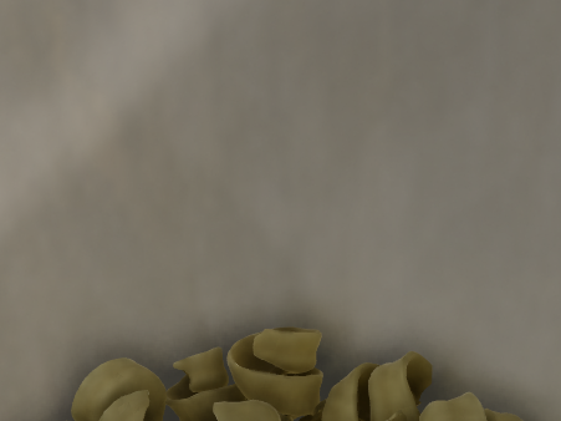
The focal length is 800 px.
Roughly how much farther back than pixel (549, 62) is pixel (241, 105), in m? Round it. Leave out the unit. 0.03
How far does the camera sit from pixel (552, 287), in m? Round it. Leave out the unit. 0.17
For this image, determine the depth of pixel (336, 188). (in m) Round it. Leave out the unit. 0.19
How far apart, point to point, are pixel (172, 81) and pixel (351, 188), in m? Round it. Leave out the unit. 0.05
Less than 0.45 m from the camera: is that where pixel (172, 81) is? yep
